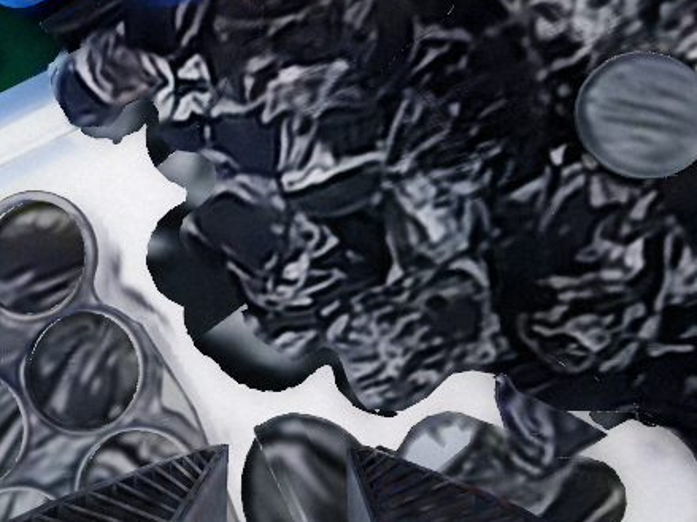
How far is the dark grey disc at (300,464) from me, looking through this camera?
~7.5 centimetres
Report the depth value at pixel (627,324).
~12.6 centimetres
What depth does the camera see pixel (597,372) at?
~13.1 centimetres
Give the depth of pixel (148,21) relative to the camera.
~12.6 centimetres
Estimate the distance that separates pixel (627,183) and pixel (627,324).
~4.2 centimetres
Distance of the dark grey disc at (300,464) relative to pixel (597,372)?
~10.3 centimetres
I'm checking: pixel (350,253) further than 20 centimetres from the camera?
No
